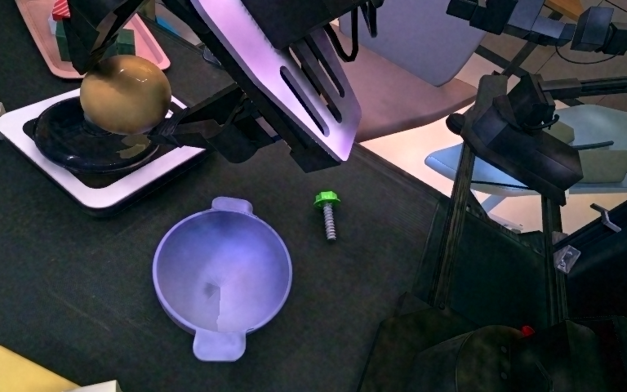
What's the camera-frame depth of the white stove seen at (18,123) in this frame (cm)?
Approx. 35.2 cm.

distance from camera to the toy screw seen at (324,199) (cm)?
Approx. 43.0 cm.

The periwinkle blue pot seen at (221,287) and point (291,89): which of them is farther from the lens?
The periwinkle blue pot seen at (221,287).

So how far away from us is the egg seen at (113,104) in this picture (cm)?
Approx. 18.3 cm.

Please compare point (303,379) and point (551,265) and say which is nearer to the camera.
Point (303,379).

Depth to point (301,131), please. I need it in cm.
Approx. 17.3 cm.

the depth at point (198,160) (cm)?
Approx. 41.9 cm.

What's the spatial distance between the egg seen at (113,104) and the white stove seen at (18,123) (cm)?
Approx. 25.7 cm.

